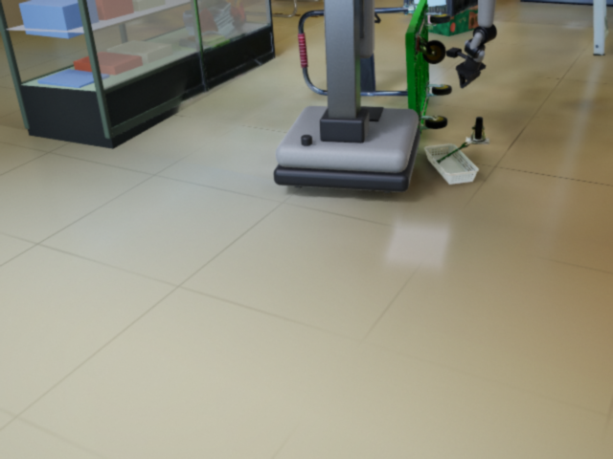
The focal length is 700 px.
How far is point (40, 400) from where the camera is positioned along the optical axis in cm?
166.6

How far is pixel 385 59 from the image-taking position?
13.376ft

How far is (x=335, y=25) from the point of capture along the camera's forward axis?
2287 millimetres

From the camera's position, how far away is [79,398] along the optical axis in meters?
1.665

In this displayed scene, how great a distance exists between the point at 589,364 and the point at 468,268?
493 mm

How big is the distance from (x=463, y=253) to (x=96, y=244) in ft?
3.918

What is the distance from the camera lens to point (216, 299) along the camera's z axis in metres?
1.999

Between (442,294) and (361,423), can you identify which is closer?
(361,423)

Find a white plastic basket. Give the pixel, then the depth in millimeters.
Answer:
(456,169), 2690 millimeters

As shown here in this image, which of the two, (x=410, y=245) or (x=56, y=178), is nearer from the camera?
(x=410, y=245)

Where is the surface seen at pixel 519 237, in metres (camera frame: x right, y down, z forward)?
(0.679, 0.026, 2.221)

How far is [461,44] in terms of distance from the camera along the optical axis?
429.1 centimetres

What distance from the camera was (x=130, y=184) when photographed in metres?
2.725

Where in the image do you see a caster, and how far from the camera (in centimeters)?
(432, 51), 276.8 centimeters

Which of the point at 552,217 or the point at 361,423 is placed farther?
the point at 552,217

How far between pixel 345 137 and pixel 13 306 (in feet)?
3.963

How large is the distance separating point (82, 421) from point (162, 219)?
977 millimetres

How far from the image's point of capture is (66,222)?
2467 mm

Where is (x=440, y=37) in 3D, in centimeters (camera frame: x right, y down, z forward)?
(85.4, -122.8, 445.8)

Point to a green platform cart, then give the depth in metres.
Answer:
[417, 70], 2.854 metres
